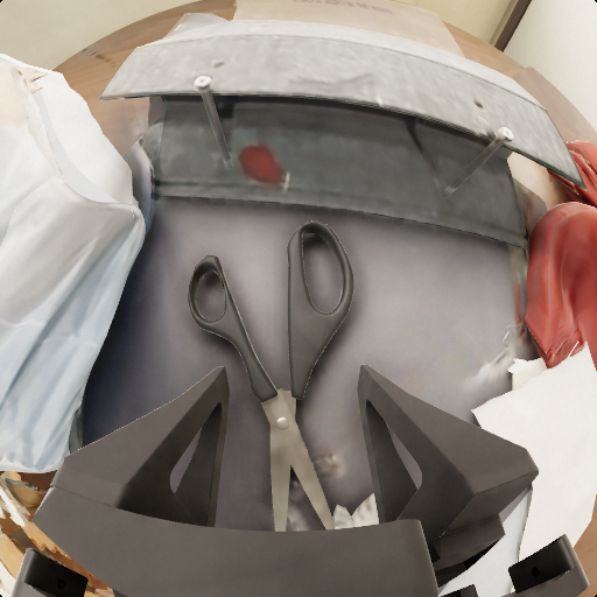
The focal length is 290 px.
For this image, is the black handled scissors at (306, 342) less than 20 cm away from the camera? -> Yes
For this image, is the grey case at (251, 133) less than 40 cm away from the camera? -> Yes
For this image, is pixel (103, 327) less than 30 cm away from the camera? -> Yes
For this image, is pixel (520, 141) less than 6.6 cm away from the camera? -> No
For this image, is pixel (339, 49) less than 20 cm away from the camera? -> Yes
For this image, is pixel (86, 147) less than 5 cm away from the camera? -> No
